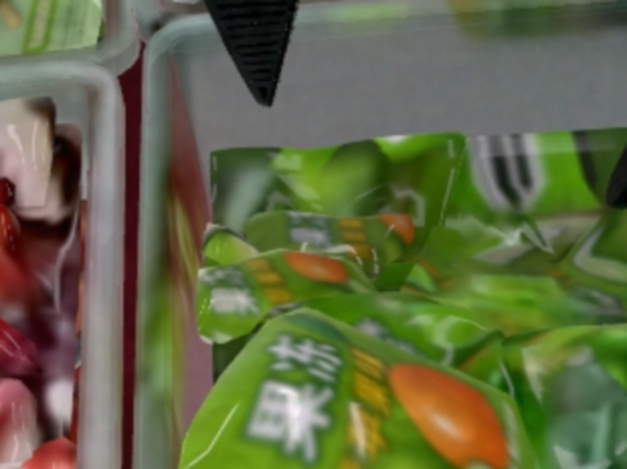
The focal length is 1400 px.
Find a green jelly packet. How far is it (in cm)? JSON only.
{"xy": [255, 209], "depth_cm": 53.9}
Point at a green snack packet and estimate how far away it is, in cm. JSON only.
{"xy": [310, 425], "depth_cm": 39.2}
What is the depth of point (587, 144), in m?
0.55
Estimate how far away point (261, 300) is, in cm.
47.9
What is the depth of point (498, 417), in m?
0.42
